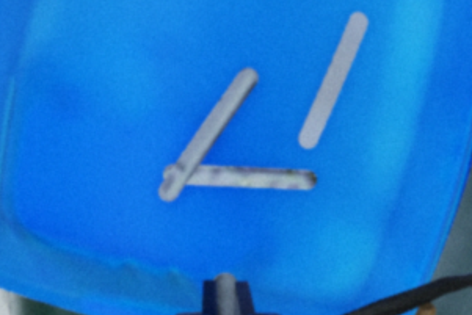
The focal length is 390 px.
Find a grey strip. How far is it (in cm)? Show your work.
Position in the image: (250, 177)
Endpoints: (193, 174), (316, 180)
Span in the image = √((316 − 193)² + (180 − 174)²) = 123 px
Real span ≈ 8.1 cm
Depth = focal length × real span ÷ span in the image = 390 × 8.1 ÷ 123 = 25.7 cm
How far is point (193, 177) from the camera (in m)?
0.246
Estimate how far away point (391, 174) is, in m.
0.251
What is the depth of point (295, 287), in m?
0.270
